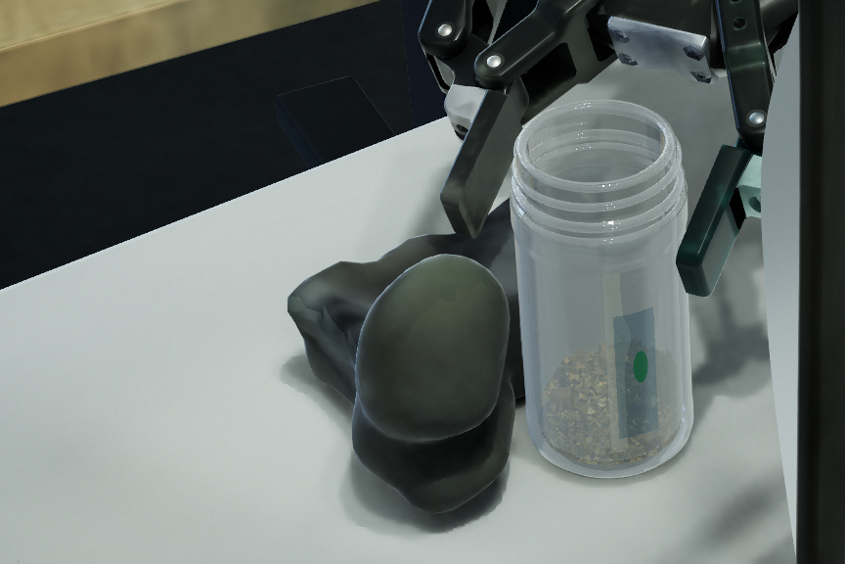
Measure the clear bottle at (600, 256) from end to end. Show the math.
Real span ≈ 10.6 cm
Edges: (596, 99), (606, 477)
Apparent span = sqrt((606 - 596)^2 + (477 - 99)^2) = 378 px
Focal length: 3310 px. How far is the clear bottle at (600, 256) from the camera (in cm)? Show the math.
Depth = focal length * real span / apparent span = 3310 * 10.6 / 378 = 92.8 cm
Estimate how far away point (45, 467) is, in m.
0.95
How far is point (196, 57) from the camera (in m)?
2.73
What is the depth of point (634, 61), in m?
0.95
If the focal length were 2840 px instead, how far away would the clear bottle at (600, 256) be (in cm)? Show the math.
Depth = focal length * real span / apparent span = 2840 * 10.6 / 378 = 79.6 cm
